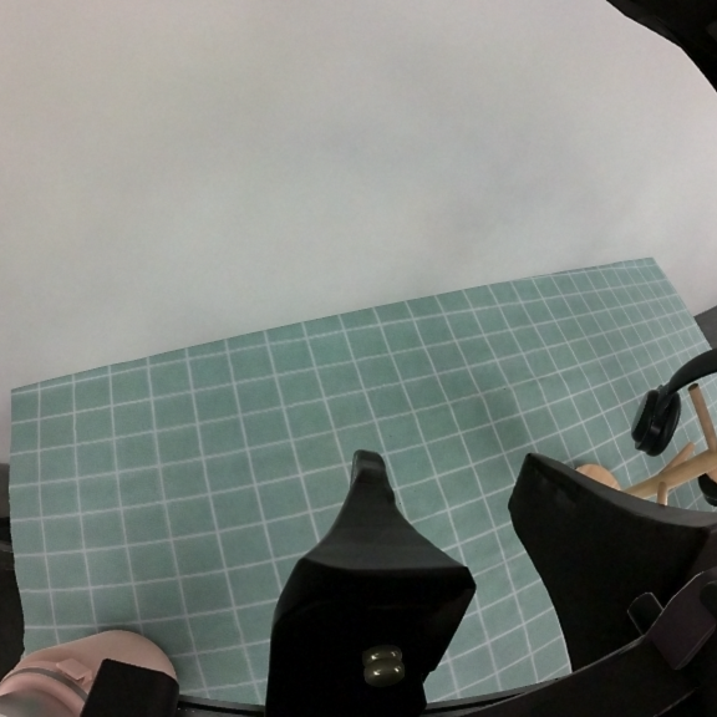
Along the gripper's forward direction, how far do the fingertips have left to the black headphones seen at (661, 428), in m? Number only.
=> 0.149
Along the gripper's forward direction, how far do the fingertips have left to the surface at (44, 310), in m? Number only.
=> 0.239
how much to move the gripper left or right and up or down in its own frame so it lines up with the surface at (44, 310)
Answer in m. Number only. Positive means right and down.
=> [-0.290, -0.018]
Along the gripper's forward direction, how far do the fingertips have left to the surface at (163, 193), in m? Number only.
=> 0.205
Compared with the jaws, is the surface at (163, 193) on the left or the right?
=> left
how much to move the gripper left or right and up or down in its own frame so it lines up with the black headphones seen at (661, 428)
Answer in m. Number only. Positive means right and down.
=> [0.285, 0.070]
